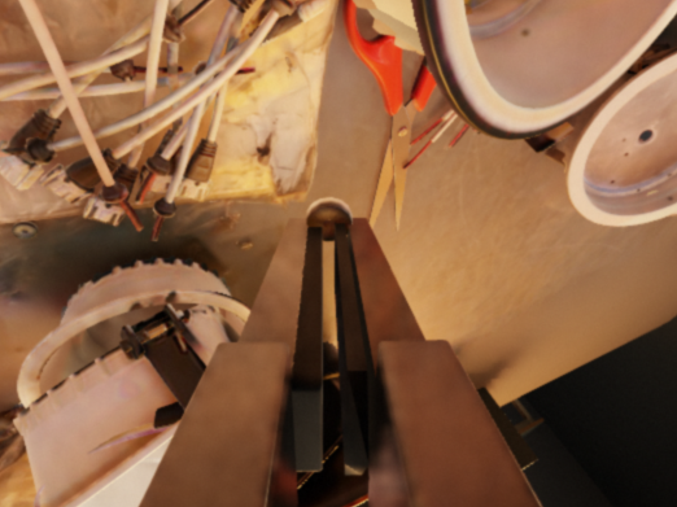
Input: Within 3 cm, is the end effector aimed at the red handled scissors seen at (391,81)?
1) No 2) Yes
Output: 1)
Input: how much up/down does the arm need to go, in the gripper's frame, to face the white housing seen at (129,384) straight on
1) 8 cm down 2) 8 cm up
Output: 1)
Input: how far sideways is the white housing seen at (129,384) from the tool tip
1) 8 cm right 2) 8 cm left
Output: 2)
Input: How far forward, along the gripper's axis, is the white housing seen at (129,384) from the tips of the jaws?
1) 4 cm 2) 7 cm 3) 2 cm 4) 1 cm
Output: 1)
Input: Question for the scene: gripper goes 6.7 cm ahead in its facing direction — is the red handled scissors seen at (391,81) still beyond it?
1) Yes 2) No
Output: 1)
